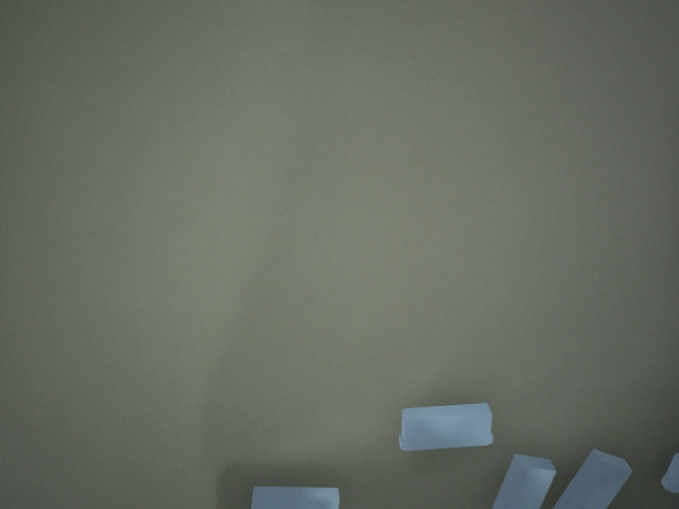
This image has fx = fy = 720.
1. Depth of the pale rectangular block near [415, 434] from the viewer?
11.0 cm
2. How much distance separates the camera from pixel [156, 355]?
10.6 cm
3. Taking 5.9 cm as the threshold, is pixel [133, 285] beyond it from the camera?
yes
